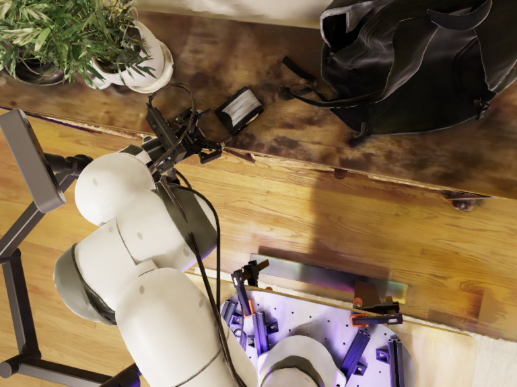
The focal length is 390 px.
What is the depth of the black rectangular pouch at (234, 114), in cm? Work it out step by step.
Physical span ≈ 11.4 cm
Edges: (223, 124), (255, 97)
Span in pixels = sqrt((255 - 223)^2 + (124 - 97)^2) = 42 px
Depth = focal length * physical span / span in pixels = 390 * 11.4 / 42 = 105.9 cm
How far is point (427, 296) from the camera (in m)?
1.665
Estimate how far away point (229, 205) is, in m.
1.883
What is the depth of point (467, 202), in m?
1.569
